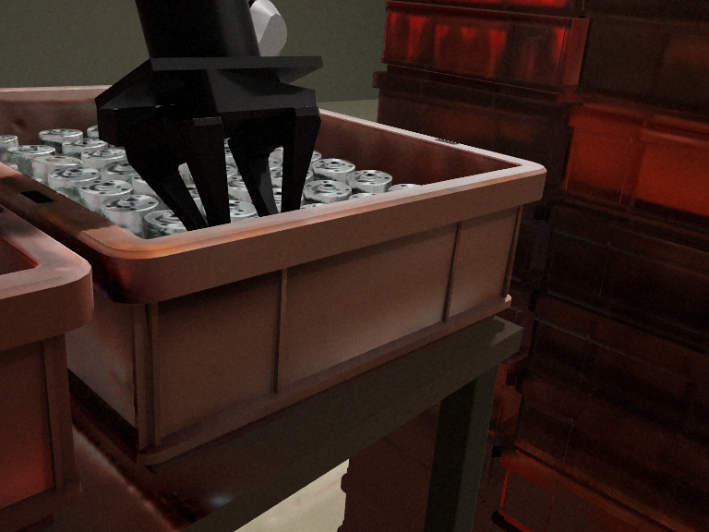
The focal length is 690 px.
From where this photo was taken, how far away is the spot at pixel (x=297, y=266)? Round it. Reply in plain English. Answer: It's about 0.36 meters away.
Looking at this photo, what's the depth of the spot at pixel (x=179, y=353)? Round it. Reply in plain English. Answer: Somewhere near 0.33 meters.
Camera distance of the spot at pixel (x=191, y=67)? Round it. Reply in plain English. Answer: Looks like 0.33 meters.
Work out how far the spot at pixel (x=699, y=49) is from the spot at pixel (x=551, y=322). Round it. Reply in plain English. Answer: It's about 0.37 meters.
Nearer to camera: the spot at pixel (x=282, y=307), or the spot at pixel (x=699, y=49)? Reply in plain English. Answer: The spot at pixel (x=282, y=307) is closest.
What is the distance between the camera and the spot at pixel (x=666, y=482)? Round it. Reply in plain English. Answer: The spot at pixel (x=666, y=482) sits about 0.83 meters away.
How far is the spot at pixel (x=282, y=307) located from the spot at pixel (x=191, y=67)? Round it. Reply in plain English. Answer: 0.12 meters or so.
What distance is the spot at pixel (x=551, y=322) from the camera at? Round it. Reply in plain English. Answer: Around 0.89 meters.
